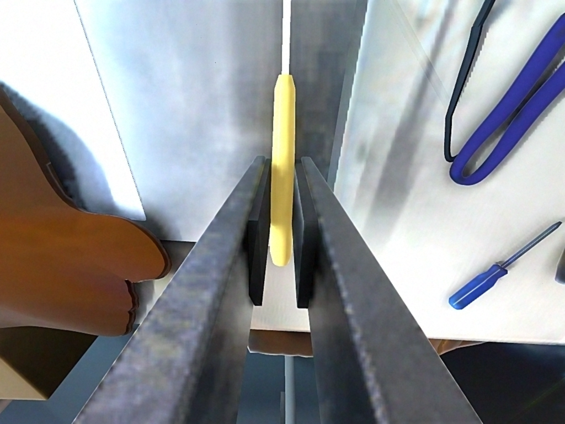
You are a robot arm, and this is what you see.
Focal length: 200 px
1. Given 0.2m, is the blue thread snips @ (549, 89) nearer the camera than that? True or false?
true
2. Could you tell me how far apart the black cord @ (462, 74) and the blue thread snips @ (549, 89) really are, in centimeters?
Best guess: 4.4cm.
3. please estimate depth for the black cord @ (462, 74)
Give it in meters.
The black cord @ (462, 74) sits about 0.103m away.
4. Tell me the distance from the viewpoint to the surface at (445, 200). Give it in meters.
Estimated at 0.138m.
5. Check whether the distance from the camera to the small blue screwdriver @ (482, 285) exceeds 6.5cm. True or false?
true
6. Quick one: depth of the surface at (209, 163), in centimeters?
Roughly 12.3cm from the viewpoint.
